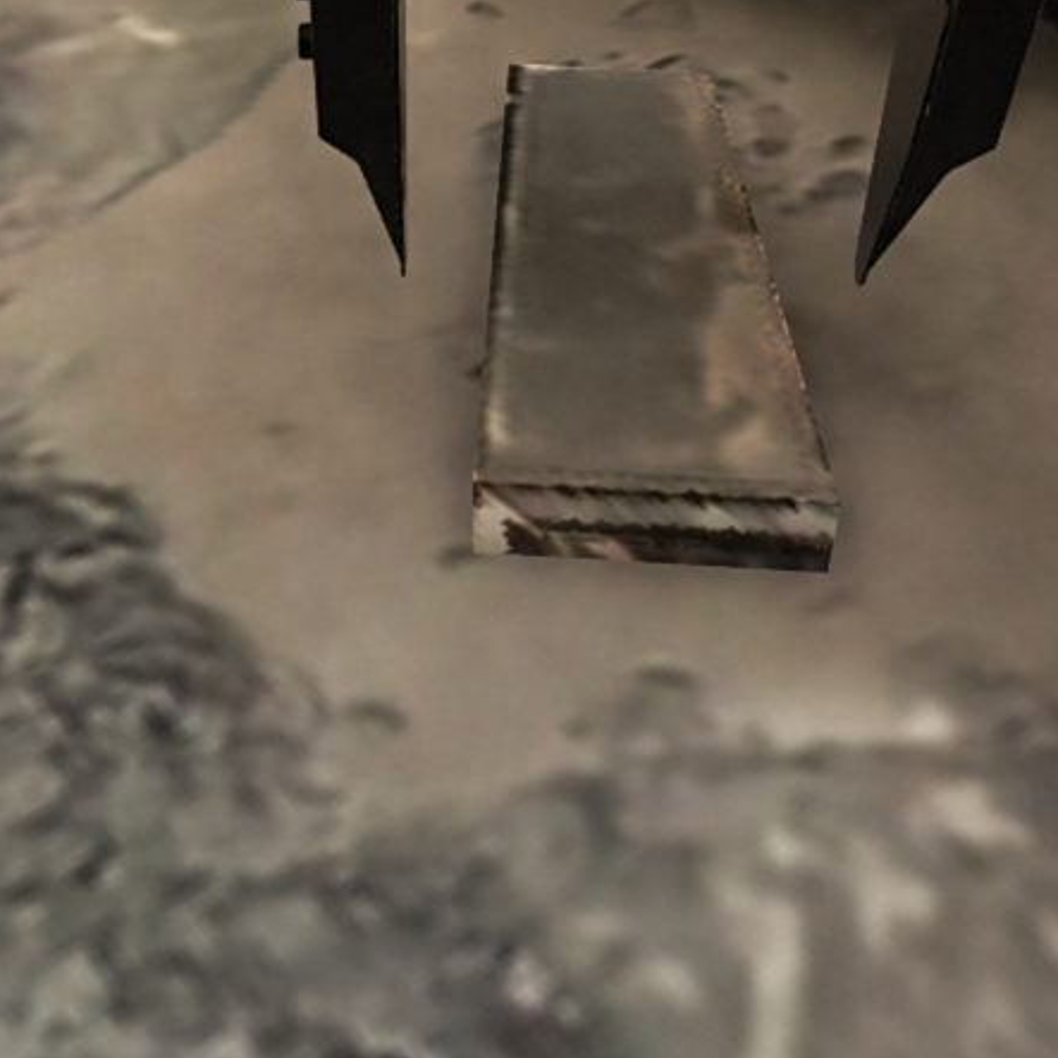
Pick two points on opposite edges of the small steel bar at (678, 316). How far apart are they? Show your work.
True span ≈ 4.6 cm
Endpoints: (487, 306), (785, 323)
Span in the image = √((785 − 487)² + (323 − 306)²) = 298 px
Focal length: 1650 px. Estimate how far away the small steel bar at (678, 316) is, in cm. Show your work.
Depth = focal length × true span ÷ span in the image = 1650 × 4.6 ÷ 298 = 25.5 cm
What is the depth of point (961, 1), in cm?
21.4
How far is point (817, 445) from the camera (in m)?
0.236
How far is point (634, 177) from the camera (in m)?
0.285
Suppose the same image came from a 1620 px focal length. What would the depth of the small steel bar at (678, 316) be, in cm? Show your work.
Depth = focal length × true span ÷ span in the image = 1620 × 4.6 ÷ 298 = 25.0 cm
